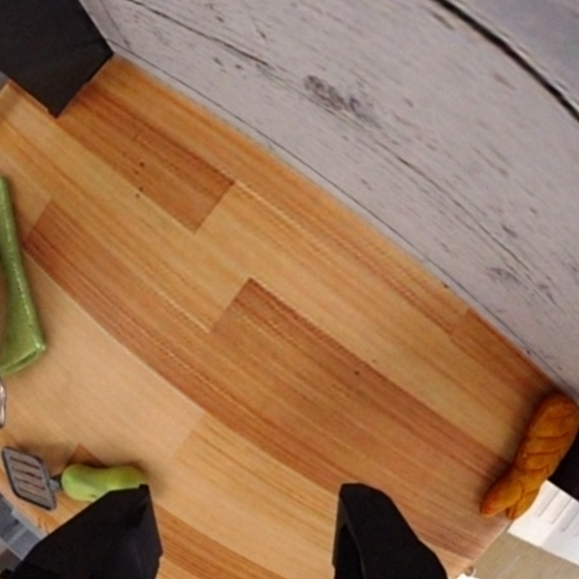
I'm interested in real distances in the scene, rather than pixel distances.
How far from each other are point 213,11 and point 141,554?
136 millimetres

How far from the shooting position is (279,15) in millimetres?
65

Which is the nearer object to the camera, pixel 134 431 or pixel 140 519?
pixel 140 519

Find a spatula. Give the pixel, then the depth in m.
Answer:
(113, 478), 0.141 m

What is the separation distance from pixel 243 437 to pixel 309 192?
0.372ft

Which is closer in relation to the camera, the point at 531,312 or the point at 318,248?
the point at 531,312

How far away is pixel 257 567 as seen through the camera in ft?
0.521

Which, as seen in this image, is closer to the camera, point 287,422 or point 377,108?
point 377,108

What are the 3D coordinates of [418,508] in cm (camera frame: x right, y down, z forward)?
(6.6, 11.3, 16.1)

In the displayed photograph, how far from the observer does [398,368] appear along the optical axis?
16.0cm

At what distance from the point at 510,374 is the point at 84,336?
8.23 inches

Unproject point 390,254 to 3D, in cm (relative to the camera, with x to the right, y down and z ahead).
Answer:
(4.5, -1.5, 16.0)

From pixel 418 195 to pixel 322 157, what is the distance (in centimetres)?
4.1

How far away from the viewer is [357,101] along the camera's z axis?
0.080 meters

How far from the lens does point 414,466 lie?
0.161 m

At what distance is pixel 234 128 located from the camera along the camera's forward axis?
15.9 cm

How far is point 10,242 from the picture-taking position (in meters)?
0.149

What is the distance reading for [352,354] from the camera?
160mm
